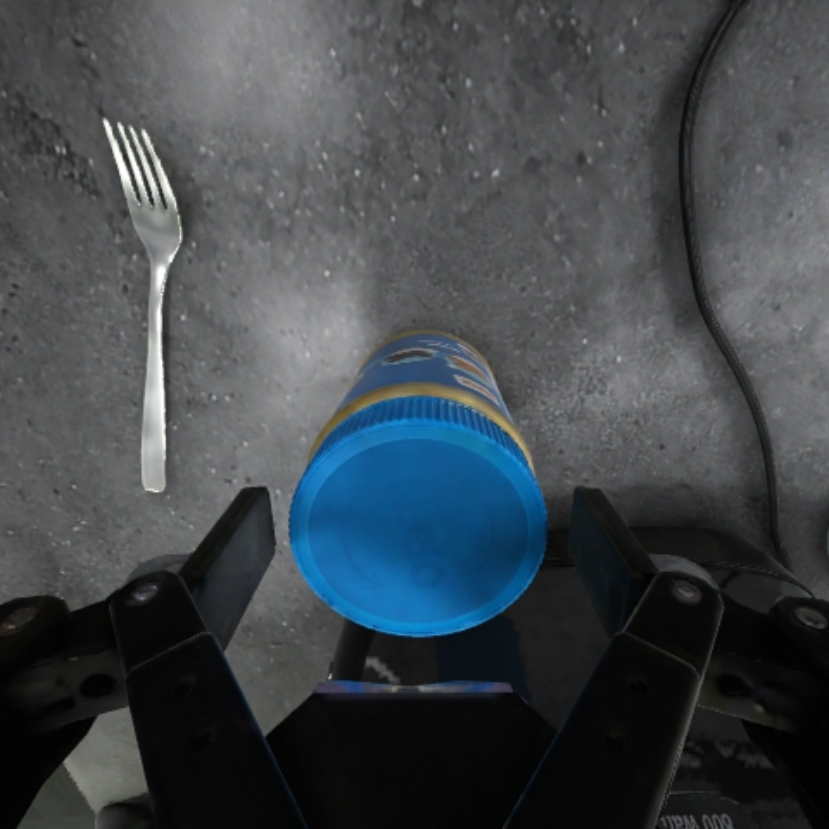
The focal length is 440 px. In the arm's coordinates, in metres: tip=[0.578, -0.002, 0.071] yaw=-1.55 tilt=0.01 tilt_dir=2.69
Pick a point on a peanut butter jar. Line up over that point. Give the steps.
Peanut butter jar: pixel (448, 358)
Where the gripper would land: (422, 486)
Gap right in the image ≈ 0.010 m
Gap up in the image ≈ 0.032 m
Image right, in the arm's axes = (cos(yaw), sin(yaw)) = (cos(-1.55), sin(-1.55)) = (0.021, -1.000)
Image up, in the arm's axes = (-sin(yaw), cos(yaw)) = (1.000, 0.021)
Move = gap right × image right + gap up × image up = 0.010 × (0.021, -1.000) + 0.032 × (1.000, 0.021) = (0.032, -0.009) m
Goal = tip + move = (0.578, -0.002) + (0.032, -0.009) = (0.610, -0.011) m
Distance to move = √(0.032² + (-0.009)²) = 0.033 m
Already lined up (within 0.02 m)? 0.033 ≥ 0.02, so no
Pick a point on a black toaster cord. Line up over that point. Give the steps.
Black toaster cord: pixel (689, 209)
Where the gripper would land: (422, 486)
Gap right in the image ≈ 0.118 m
Gap up in the image ≈ 0.088 m
Image right, in the arm's axes = (cos(yaw), sin(yaw)) = (cos(-1.55), sin(-1.55)) = (0.021, -1.000)
Image up, in the arm's axes = (-sin(yaw), cos(yaw)) = (1.000, 0.021)
Move = gap right × image right + gap up × image up = 0.118 × (0.021, -1.000) + 0.088 × (1.000, 0.021) = (0.090, -0.116) m
Goal = tip + move = (0.578, -0.002) + (0.090, -0.116) = (0.668, -0.118) m
Distance to move = √(0.090² + (-0.116)²) = 0.147 m
Already lined up (within 0.02 m)? 0.147 ≥ 0.02, so no
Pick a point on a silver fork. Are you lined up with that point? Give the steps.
Silver fork: pixel (164, 246)
Where the gripper would land: (422, 486)
Gap right in the image ≈ -0.124 m
Gap up in the image ≈ 0.073 m
Image right, in the arm's axes = (cos(yaw), sin(yaw)) = (cos(-1.55), sin(-1.55)) = (0.021, -1.000)
Image up, in the arm's axes = (-sin(yaw), cos(yaw)) = (1.000, 0.021)
Move = gap right × image right + gap up × image up = -0.124 × (0.021, -1.000) + 0.073 × (1.000, 0.021) = (0.070, 0.126) m
Goal = tip + move = (0.578, -0.002) + (0.070, 0.126) = (0.648, 0.124) m
Distance to move = √(0.070² + 0.126²) = 0.144 m
Lined up (within 0.02 m)? 0.144 ≥ 0.02, so no
